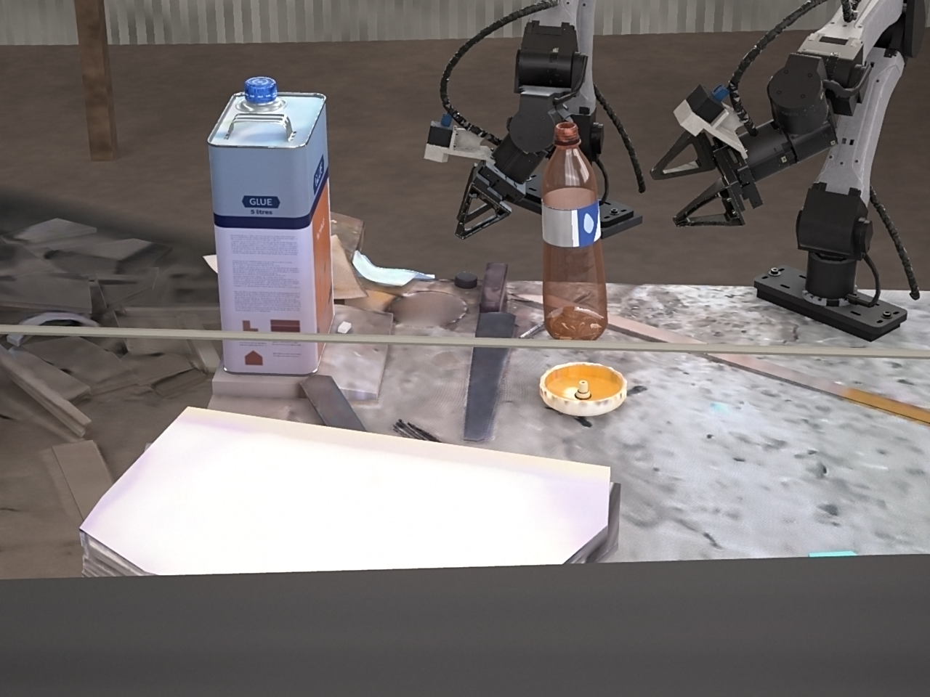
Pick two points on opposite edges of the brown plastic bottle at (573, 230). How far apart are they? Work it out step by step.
Real size ≈ 6.9 cm
Edges: (542, 232), (600, 230)
Apparent size = sqrt((600 - 542)^2 + (232 - 230)^2) = 58 px
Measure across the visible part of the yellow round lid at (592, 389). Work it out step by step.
Real size ≈ 10.0 cm
Edges: (540, 389), (626, 389)
Apparent size = 626 - 540 = 86 px
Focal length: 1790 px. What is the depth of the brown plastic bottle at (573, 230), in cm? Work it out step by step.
Depth = focal length * real size / apparent size = 1790 * 6.9 / 58 = 212.9 cm
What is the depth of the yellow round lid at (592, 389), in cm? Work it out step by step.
Depth = focal length * real size / apparent size = 1790 * 10.0 / 86 = 208.1 cm
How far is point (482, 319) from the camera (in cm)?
226.2
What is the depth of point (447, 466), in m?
1.586
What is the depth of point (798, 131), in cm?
198.1
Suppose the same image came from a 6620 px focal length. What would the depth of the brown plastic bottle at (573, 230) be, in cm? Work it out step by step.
Depth = focal length * real size / apparent size = 6620 * 6.9 / 58 = 787.6 cm
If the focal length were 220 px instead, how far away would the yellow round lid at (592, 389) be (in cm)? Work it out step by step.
Depth = focal length * real size / apparent size = 220 * 10.0 / 86 = 25.6 cm
